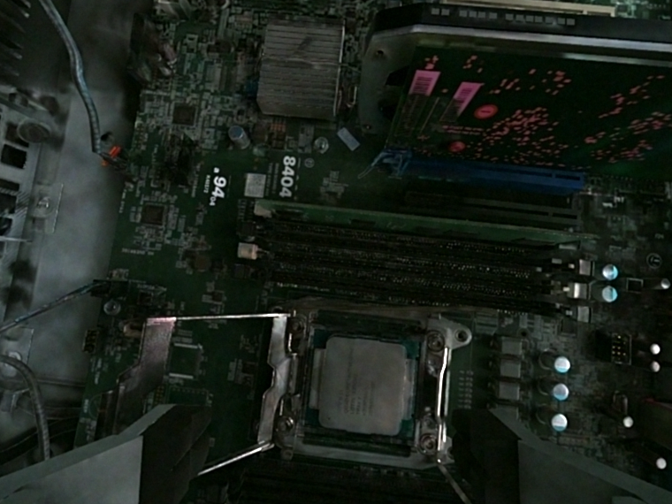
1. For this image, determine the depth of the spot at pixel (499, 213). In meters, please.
About 0.124 m.
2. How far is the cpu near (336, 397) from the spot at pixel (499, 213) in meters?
~0.119 m
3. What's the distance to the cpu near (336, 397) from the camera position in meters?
Looks like 0.120 m.
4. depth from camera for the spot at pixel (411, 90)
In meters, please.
The depth is 0.087 m.
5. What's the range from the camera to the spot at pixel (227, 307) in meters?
The spot at pixel (227, 307) sits about 0.133 m away.
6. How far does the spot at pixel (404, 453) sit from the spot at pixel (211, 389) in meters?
approx 0.101 m
